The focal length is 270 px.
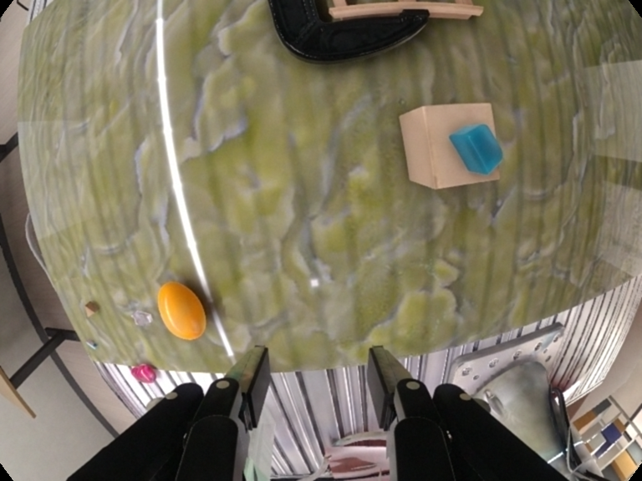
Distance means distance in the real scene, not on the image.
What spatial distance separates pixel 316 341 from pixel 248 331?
79 mm

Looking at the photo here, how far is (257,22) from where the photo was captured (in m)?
0.19

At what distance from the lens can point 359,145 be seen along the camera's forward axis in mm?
227

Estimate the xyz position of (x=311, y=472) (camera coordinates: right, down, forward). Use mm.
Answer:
(-21, 510, 438)

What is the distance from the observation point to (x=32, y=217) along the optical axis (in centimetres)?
24.3

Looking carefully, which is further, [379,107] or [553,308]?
[553,308]

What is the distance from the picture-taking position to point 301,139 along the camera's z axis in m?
0.23

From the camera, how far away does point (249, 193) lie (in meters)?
0.24

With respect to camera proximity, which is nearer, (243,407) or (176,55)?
(243,407)

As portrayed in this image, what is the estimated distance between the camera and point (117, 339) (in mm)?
305

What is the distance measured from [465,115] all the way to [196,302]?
0.29 meters

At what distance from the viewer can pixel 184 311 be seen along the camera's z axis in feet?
0.78

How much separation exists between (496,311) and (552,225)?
0.437 feet

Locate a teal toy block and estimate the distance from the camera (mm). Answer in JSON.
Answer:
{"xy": [488, 154], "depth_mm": 143}

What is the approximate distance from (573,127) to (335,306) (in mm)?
372

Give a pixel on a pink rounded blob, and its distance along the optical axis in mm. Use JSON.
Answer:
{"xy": [137, 372], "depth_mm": 302}

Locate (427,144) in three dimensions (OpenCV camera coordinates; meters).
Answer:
(0.075, -0.068, 0.172)

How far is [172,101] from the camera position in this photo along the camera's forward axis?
210 mm

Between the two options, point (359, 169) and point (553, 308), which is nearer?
point (359, 169)
